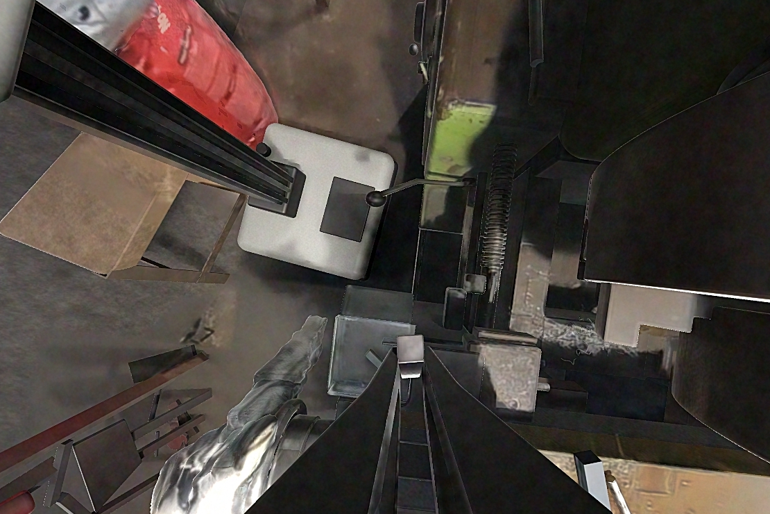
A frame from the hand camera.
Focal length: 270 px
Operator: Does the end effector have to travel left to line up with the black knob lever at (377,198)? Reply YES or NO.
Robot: YES
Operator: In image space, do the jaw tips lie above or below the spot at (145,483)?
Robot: above
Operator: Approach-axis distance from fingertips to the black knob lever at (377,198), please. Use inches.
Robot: 17.0 in
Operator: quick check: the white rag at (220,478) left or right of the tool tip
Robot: left
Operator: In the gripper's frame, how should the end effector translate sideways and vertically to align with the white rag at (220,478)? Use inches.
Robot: left 7.9 in, down 9.5 in
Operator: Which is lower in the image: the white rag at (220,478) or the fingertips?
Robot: the white rag at (220,478)
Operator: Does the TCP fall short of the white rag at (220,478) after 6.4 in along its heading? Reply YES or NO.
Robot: NO
